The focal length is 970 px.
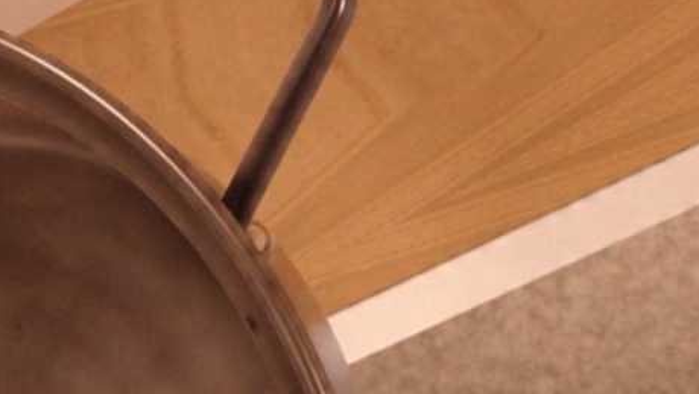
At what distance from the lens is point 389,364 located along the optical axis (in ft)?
2.240

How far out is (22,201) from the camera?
0.356 feet

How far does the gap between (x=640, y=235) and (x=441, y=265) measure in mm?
456

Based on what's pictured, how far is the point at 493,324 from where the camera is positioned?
2.184 feet

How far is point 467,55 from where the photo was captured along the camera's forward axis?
216 mm

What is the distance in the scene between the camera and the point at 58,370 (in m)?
0.107

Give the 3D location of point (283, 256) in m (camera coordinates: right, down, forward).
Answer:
(-0.006, 0.006, 0.094)

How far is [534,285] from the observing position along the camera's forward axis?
2.160 feet

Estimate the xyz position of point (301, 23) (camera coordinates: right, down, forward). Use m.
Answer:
(-0.011, -0.041, 0.224)

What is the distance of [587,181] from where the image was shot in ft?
0.694

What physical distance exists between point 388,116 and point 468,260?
1.47 inches

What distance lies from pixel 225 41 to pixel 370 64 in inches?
1.40

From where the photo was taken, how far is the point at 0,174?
0.109 meters

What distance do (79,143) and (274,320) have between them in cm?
4.7

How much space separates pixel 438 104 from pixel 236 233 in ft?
0.502

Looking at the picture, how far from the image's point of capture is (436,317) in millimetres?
220

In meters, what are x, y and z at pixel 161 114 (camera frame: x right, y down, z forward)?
(-0.045, -0.020, 0.233)

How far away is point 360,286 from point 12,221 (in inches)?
4.85
